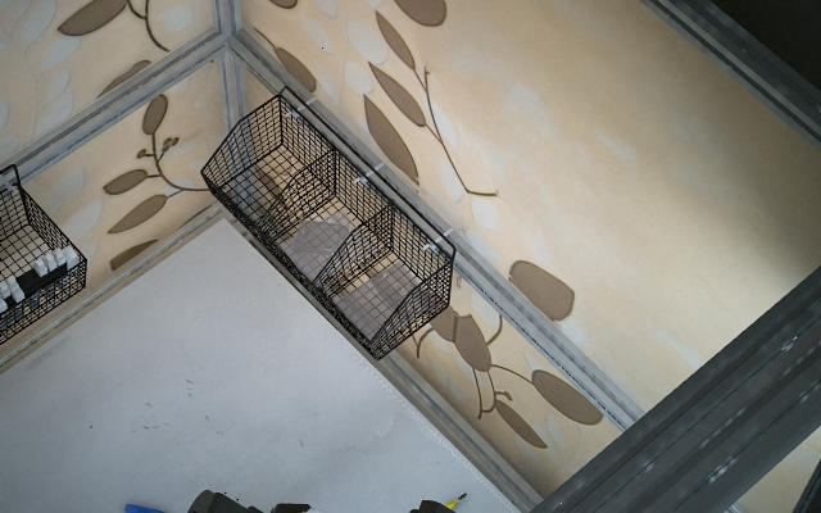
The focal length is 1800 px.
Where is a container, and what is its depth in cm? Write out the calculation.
Pixel: (336, 235)
Edges: (319, 255), (322, 222)
Size in pixels = sqrt((322 - 319)**2 + (255 - 222)**2) = 33 px
Physical size ~ 4.8 cm
Distance = focal length * physical size / size in pixels = 1800 * 4.8 / 33 = 261.8 cm
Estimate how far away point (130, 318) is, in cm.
278.0
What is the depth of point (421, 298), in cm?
236.9
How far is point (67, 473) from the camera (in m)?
2.643
